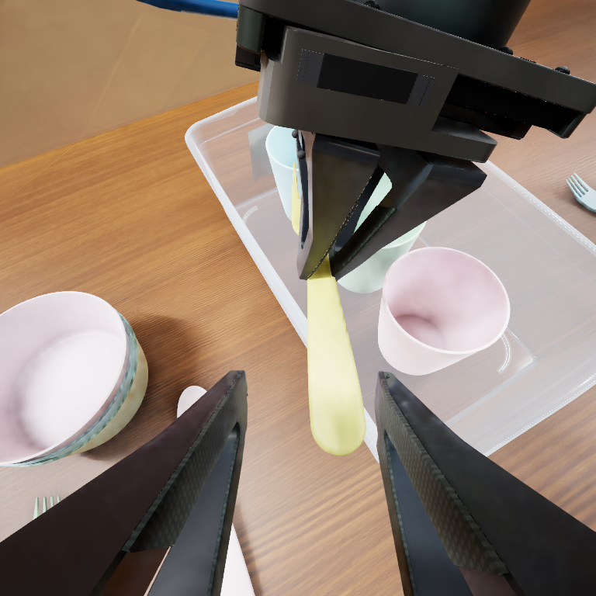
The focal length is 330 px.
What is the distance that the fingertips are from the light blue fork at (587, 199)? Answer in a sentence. The fingertips are 41.1 centimetres from the light blue fork at (587, 199).
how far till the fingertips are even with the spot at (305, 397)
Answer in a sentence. I'd say 12.0 centimetres.
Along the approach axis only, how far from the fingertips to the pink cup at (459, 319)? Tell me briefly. Looks like 14.2 centimetres.
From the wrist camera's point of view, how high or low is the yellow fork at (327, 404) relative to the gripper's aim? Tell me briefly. About 3.0 centimetres down.
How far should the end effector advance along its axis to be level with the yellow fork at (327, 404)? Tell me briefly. 2.2 centimetres more.
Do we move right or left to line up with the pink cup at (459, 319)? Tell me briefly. Right, no doubt.
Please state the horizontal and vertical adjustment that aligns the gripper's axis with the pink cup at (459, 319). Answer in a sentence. In the tool frame, pointing the fingers straight at the pink cup at (459, 319) calls for a shift of 11.6 centimetres right and 6.7 centimetres down.
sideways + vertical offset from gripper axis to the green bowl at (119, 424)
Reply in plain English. 13.6 centimetres left and 12.6 centimetres down in the end effector's frame.
